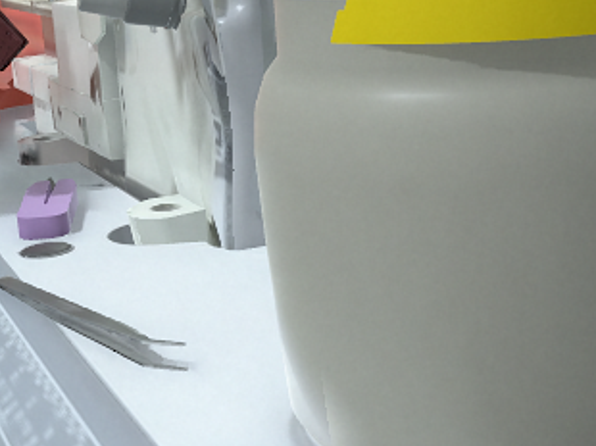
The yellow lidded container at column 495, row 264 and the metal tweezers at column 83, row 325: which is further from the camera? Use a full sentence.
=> Seen from the camera, of the yellow lidded container at column 495, row 264 and the metal tweezers at column 83, row 325 the further one is the metal tweezers.
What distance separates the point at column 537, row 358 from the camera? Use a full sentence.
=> The estimated depth of the point at column 537, row 358 from the camera is 264 millimetres.
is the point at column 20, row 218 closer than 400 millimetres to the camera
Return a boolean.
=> False
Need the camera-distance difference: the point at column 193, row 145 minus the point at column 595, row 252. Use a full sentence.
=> Depth-wise, the point at column 193, row 145 exceeds the point at column 595, row 252 by 279 millimetres.
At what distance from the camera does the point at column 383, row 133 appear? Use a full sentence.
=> From the viewpoint of this photo, the point at column 383, row 133 is 256 millimetres away.
